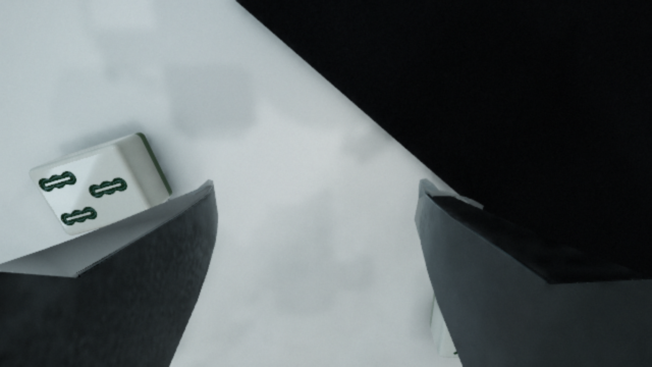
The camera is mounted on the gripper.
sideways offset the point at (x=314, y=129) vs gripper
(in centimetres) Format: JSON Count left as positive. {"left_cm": 0.3}
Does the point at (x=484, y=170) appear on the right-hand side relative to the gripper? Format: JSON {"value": true}
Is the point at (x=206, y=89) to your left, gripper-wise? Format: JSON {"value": true}
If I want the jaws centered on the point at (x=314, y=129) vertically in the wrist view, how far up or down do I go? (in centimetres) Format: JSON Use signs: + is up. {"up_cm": 0.6}
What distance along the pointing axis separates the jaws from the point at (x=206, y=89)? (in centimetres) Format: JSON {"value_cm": 6.3}
